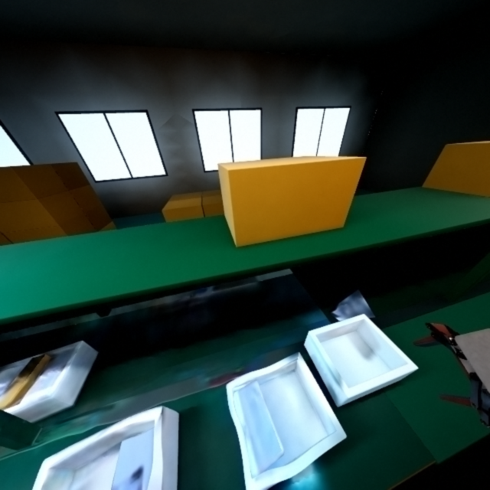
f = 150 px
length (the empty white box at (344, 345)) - 282 mm
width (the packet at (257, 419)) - 84 mm
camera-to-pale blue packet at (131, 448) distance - 365 mm
